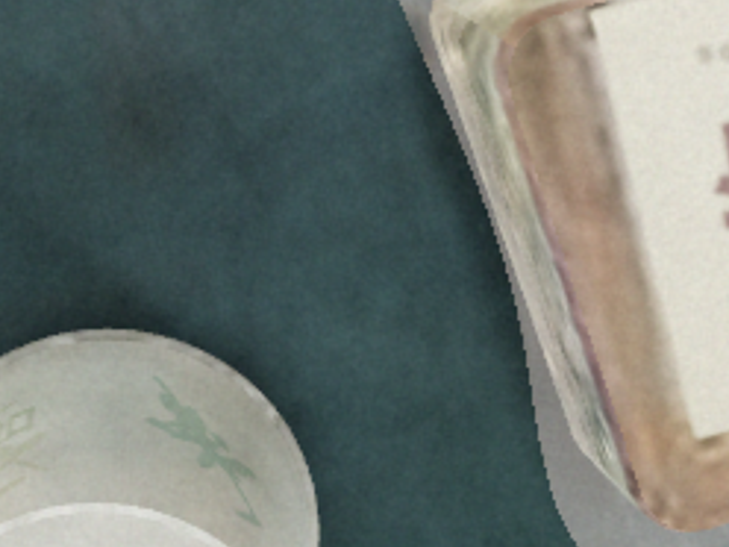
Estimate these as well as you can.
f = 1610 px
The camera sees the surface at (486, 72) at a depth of 24.8 cm.
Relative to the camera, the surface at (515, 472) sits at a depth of 28.2 cm.
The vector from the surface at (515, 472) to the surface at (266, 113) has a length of 7.6 cm.
